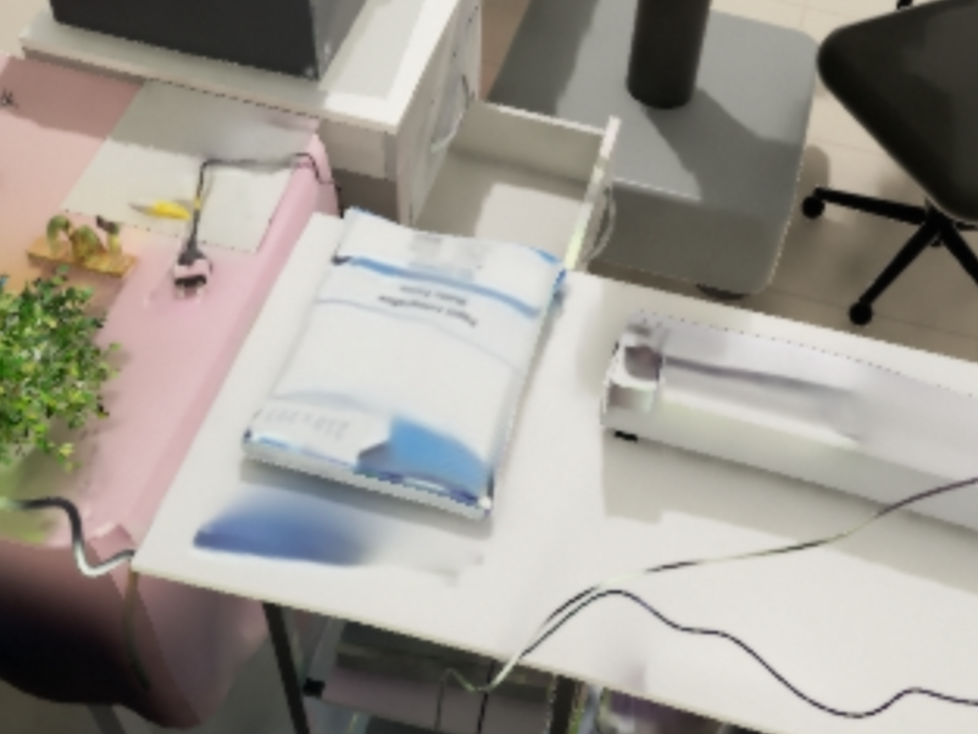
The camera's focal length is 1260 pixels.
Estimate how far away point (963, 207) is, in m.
2.017
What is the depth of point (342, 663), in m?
1.450
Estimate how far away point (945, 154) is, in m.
2.044
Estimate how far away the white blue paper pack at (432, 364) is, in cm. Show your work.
True size ≈ 23.5 cm
Opposite edges: (300, 324), (521, 392)
Size in pixels = √((521 - 300)² + (392 - 324)²) = 231 px
Depth = focal length · true size / size in pixels = 1260 · 23.5 / 231 = 128.2 cm
